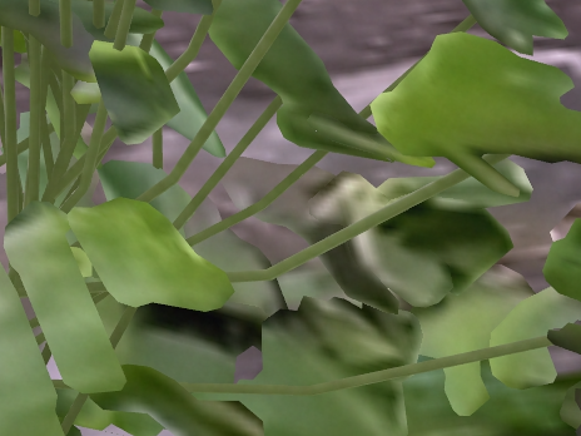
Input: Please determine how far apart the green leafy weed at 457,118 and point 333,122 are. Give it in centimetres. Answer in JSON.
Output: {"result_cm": 8.0}
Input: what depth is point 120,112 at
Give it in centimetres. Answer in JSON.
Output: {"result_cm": 41.8}
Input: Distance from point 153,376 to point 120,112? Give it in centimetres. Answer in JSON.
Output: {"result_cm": 3.9}
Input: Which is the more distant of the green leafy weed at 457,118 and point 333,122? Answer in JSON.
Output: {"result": "point 333,122"}
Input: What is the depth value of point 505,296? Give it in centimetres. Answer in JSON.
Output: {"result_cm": 61.1}
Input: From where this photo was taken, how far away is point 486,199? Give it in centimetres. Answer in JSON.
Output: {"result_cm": 60.0}
